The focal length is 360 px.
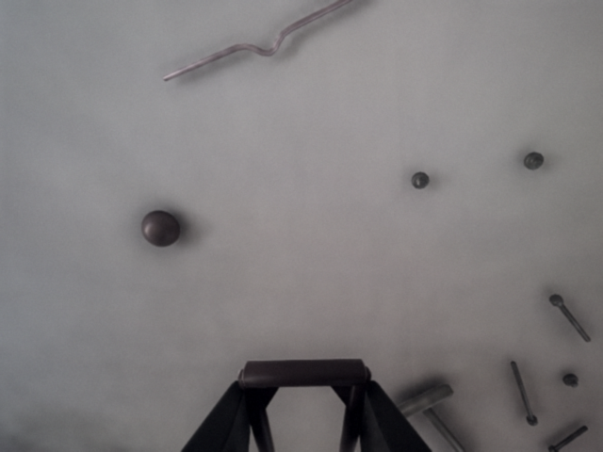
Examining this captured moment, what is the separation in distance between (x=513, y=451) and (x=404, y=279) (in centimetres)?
8.5

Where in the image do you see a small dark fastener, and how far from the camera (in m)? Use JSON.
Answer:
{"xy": [559, 445], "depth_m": 0.125}

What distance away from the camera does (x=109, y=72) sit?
0.082m

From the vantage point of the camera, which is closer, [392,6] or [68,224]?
[392,6]

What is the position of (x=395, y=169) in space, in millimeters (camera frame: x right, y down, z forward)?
(23, -14, 90)

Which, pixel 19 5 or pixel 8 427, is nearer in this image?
pixel 19 5

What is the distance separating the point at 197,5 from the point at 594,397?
163 millimetres

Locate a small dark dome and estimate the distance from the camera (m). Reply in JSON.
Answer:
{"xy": [158, 225], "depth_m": 0.091}

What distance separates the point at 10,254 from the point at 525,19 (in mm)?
141

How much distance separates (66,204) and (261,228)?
51 mm

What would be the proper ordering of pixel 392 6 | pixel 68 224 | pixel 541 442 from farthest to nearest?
pixel 541 442 > pixel 68 224 > pixel 392 6

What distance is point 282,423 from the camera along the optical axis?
0.126m

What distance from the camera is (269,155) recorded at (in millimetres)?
89

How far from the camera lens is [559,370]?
4.53 inches

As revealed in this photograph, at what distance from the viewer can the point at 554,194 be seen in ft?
0.302

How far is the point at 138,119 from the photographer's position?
0.283ft

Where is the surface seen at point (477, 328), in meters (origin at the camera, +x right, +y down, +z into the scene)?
(0.053, 0.031, 0.109)

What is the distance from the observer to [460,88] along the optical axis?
8.3 cm

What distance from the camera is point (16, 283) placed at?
0.345 ft
